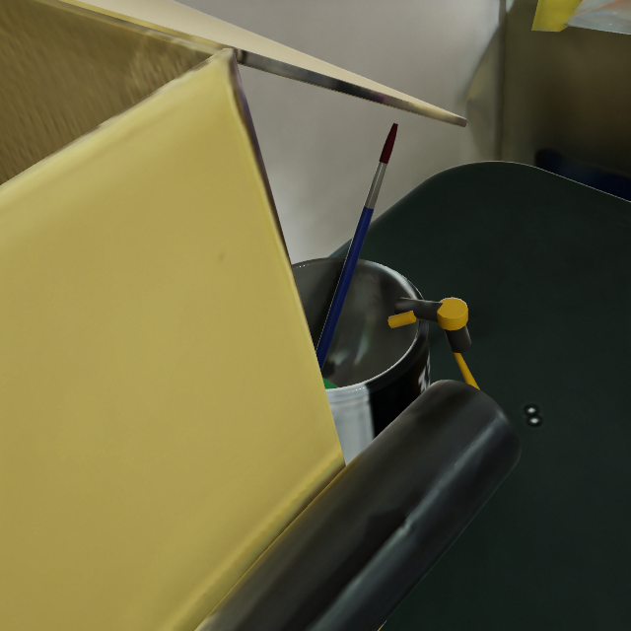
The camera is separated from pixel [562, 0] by 58.4 centimetres.
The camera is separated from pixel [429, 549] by 20.6 centimetres.
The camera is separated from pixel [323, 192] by 61.2 centimetres.
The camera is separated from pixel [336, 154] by 60.6 centimetres.
